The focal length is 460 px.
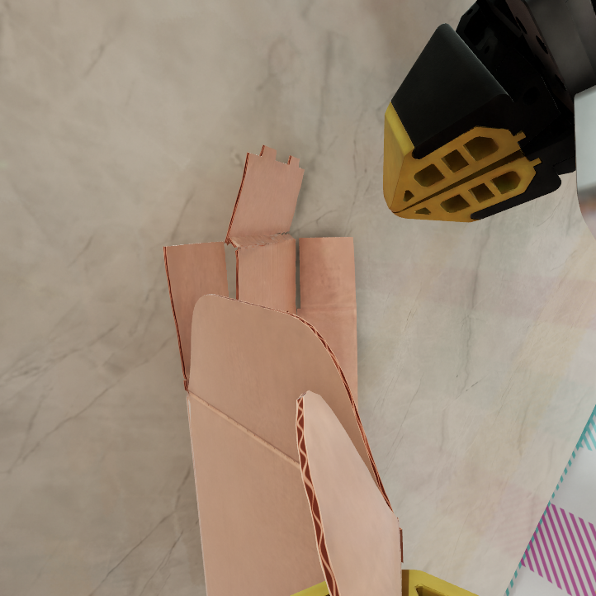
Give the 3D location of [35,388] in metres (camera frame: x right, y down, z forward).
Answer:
(-0.120, 0.045, 0.230)

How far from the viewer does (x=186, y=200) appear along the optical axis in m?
0.255

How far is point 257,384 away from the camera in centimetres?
11.6

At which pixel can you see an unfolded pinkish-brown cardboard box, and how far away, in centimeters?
(271, 423), 11.3 centimeters

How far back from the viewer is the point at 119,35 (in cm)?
23.3

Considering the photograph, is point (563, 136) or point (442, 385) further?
point (442, 385)

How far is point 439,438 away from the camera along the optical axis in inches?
15.08

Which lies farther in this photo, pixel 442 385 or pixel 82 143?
pixel 442 385

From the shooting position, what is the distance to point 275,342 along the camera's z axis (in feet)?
0.343

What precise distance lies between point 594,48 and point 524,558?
23.54 inches

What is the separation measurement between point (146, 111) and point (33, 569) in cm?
23.3

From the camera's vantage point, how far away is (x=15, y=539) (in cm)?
23.1

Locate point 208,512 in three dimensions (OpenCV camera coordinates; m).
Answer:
(-0.031, 0.078, 0.161)

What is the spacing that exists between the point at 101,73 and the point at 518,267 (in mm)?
349

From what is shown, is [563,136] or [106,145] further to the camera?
[106,145]

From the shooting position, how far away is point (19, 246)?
0.222 meters

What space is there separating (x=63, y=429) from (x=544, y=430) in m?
0.474

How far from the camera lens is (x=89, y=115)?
0.756ft
